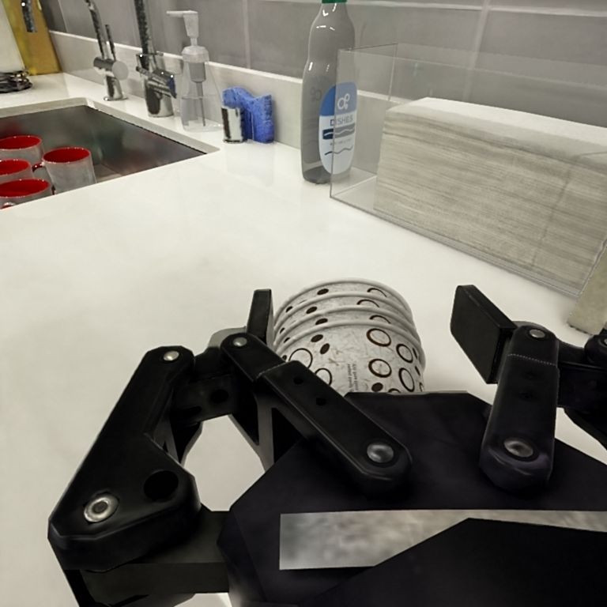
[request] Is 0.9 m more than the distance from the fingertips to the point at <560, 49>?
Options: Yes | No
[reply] Yes
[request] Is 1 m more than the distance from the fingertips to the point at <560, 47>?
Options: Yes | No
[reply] Yes
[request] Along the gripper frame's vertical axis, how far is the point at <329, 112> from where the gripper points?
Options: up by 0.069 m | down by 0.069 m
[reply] up by 0.069 m
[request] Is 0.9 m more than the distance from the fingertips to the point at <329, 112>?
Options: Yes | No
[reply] Yes
